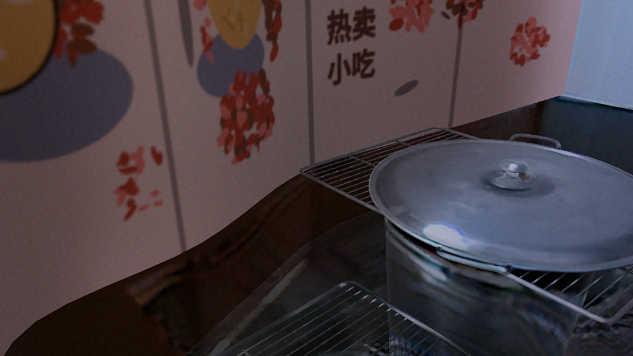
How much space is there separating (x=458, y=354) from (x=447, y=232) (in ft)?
0.74

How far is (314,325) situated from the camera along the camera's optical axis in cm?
111.5

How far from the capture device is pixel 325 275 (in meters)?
1.28

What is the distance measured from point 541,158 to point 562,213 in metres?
0.21

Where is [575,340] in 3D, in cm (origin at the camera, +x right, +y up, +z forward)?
(53.2, -33.3, 106.6)

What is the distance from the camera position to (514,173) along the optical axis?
823mm

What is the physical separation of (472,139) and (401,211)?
360 mm

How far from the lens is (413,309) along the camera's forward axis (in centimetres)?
83.5

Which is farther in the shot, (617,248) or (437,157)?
(437,157)

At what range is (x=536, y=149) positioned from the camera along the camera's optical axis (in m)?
0.98

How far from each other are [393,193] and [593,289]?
2.299 feet

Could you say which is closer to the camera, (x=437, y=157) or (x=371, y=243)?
(x=437, y=157)

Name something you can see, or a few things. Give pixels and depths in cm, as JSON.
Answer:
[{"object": "large wire grid", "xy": [414, 133], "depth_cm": 109.9}, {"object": "round pot lid", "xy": [537, 190], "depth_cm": 79.9}]

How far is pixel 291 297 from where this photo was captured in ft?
3.94

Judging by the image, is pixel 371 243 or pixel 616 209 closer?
pixel 616 209

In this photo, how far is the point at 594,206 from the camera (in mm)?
760

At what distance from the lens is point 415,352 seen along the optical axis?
2.864ft

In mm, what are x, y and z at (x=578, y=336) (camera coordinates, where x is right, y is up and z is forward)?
(544, -329, 1075)
